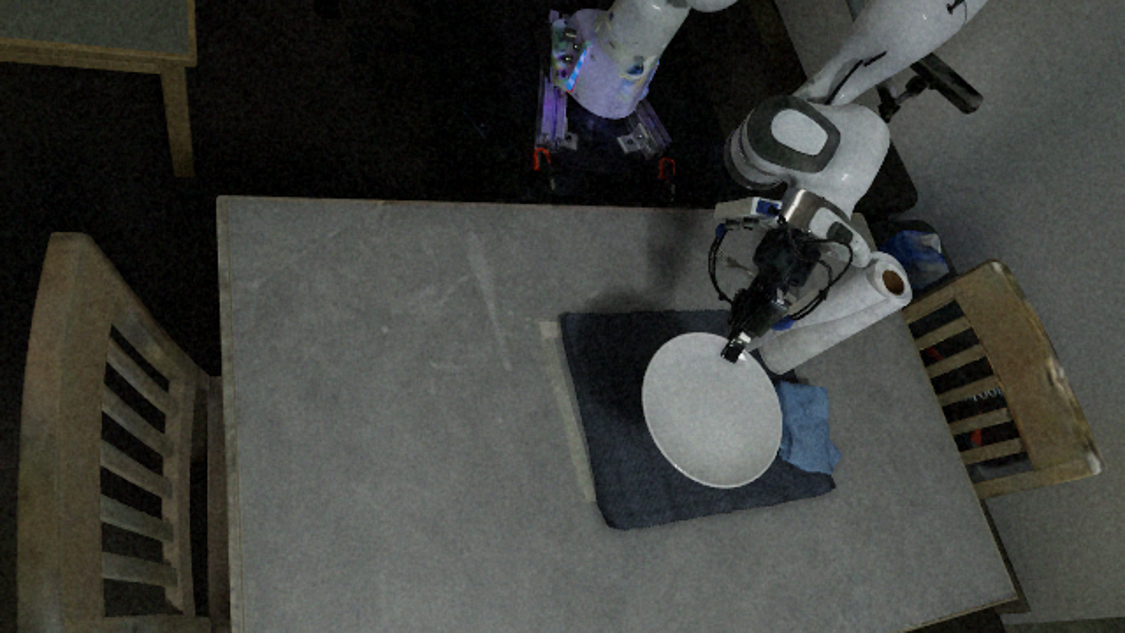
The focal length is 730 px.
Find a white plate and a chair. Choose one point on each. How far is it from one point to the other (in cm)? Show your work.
White plate: pixel (691, 414), depth: about 90.4 cm
Chair: pixel (65, 329), depth: about 75.2 cm
Gap in the image plane: about 67.8 cm
Depth gap = 90.4 - 75.2 = 15.2 cm
Total distance = sqrt(gap in the image plane^2 + depth gap^2) = sqrt(67.8^2 + 15.2^2) = 69.5 cm
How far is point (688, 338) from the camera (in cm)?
93.0
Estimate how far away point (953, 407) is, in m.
1.86
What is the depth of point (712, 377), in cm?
93.6
